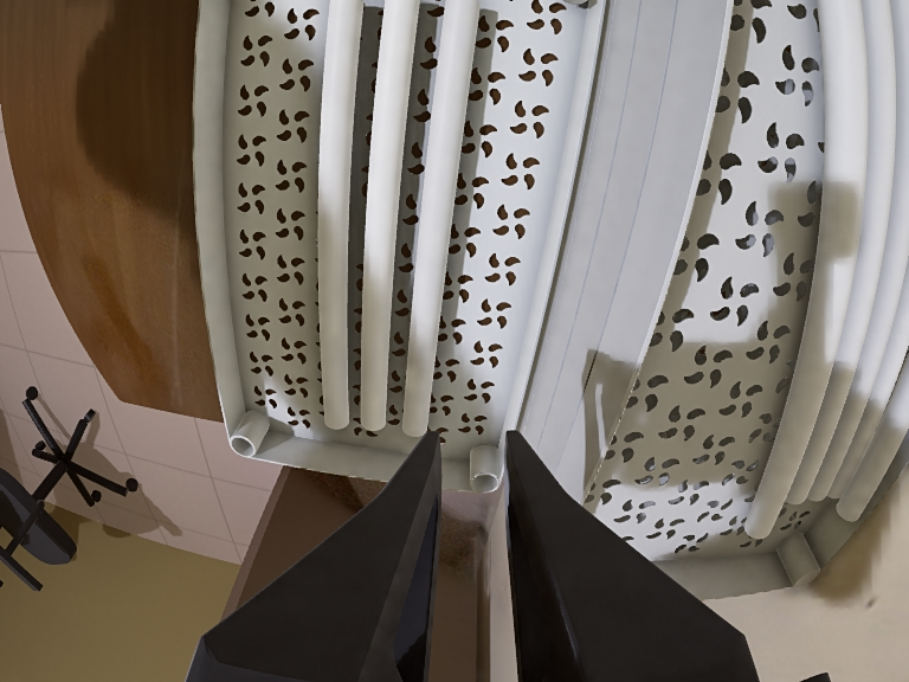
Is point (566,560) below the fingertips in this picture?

Yes.

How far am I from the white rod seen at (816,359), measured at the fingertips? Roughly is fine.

I estimate 15 centimetres.

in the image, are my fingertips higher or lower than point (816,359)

In the image, the fingertips appear lower than point (816,359).

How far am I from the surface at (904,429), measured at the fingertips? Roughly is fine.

I estimate 23 centimetres.

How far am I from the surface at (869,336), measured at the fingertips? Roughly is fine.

I estimate 18 centimetres.

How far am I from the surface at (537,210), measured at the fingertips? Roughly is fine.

I estimate 17 centimetres.

